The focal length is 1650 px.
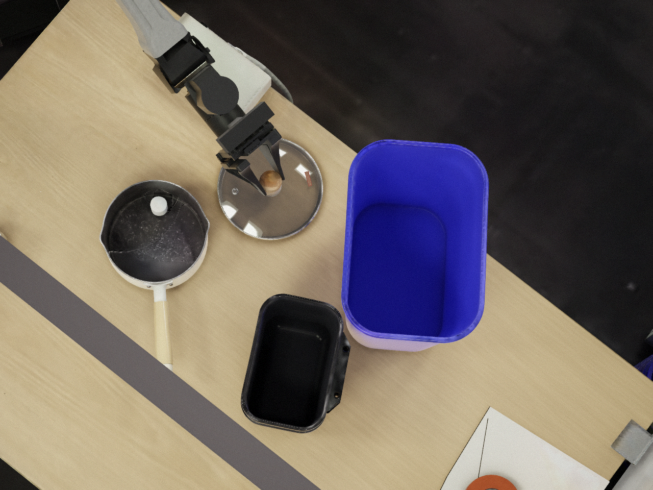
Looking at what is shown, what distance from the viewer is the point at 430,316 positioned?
2.641 metres

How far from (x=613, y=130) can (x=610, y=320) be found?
404mm

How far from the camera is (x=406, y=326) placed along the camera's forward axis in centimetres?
263.6

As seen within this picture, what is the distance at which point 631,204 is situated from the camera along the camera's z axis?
346.5 centimetres

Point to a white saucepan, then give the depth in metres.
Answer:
[141, 255], 2.636 metres

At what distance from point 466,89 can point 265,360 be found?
113.1 cm

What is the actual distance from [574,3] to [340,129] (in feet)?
1.891

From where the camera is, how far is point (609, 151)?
11.430ft

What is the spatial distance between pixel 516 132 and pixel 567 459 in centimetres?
104.5

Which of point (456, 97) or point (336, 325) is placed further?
point (456, 97)

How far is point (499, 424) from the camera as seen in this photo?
2614 mm

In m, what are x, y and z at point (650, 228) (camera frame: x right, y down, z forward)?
(0.677, -0.035, 3.457)

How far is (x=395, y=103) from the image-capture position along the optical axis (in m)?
3.481

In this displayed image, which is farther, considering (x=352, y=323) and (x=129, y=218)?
(x=129, y=218)

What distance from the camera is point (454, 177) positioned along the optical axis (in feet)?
8.154

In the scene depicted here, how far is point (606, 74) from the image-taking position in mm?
3516

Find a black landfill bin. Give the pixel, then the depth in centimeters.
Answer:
(310, 369), 256.6 centimeters

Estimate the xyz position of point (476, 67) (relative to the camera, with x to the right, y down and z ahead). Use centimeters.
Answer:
(31.8, -37.6, 350.5)

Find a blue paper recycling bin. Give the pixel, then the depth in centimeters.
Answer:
(432, 190), 257.9 centimeters

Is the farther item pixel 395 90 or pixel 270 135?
pixel 395 90
